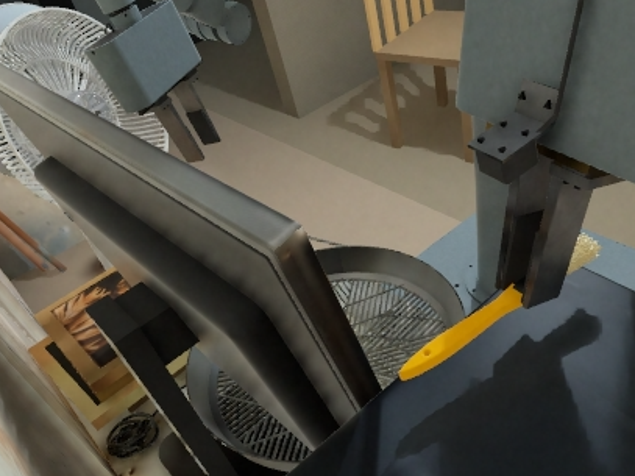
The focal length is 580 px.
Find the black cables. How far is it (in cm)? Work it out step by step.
Pixel: (109, 447)
Endpoints: (120, 419), (141, 452)
Span in the image = √((141 − 120)² + (452 − 419)²) = 39 px
Real span ≈ 5.6 cm
Depth = focal length × real span / span in the image = 580 × 5.6 / 39 = 83.3 cm
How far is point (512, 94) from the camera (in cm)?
31.6
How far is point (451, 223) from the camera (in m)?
2.171
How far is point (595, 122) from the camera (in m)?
0.277
